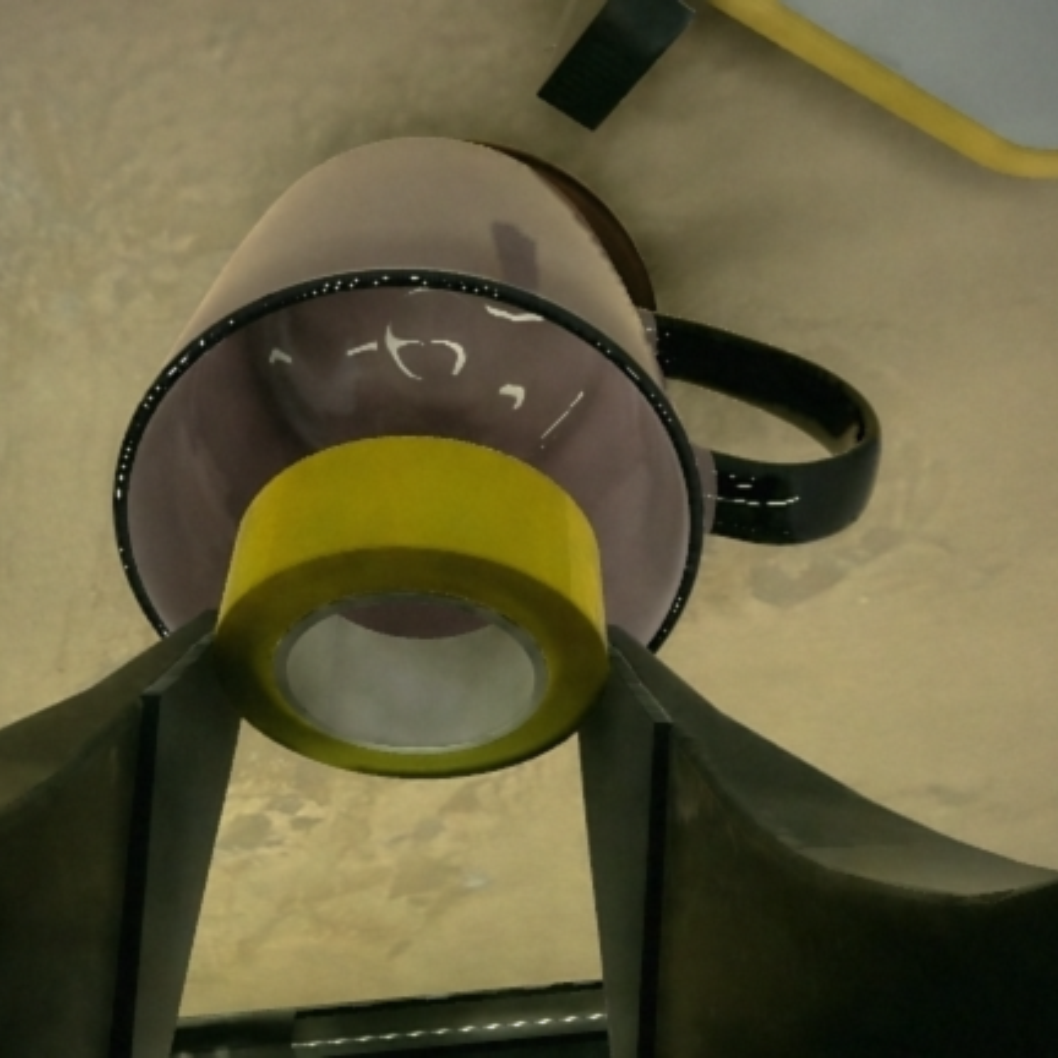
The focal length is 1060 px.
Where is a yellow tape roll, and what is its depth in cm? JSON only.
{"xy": [331, 704], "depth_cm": 13.6}
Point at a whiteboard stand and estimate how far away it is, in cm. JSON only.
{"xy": [613, 50], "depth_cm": 17.8}
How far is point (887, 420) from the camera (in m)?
0.254
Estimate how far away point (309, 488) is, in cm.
12.0
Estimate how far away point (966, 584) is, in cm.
28.1
